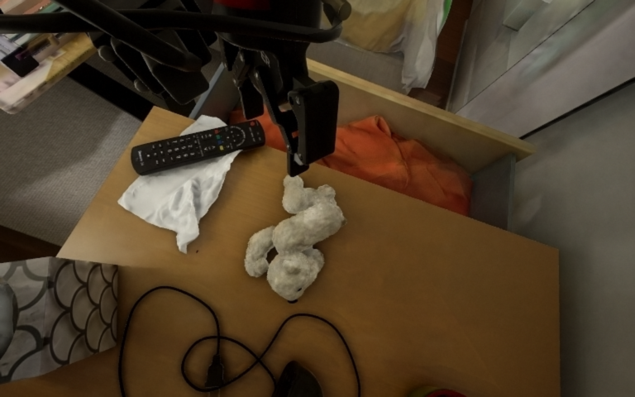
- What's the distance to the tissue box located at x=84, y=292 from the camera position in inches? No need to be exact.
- 13 in
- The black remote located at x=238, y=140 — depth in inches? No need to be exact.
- 18 in
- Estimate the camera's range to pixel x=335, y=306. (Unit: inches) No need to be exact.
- 17 in
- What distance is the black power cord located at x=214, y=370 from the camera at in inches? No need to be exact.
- 14 in
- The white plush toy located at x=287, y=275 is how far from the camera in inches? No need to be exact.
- 14 in
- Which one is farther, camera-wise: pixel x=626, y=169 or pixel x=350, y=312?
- Pixel x=626, y=169
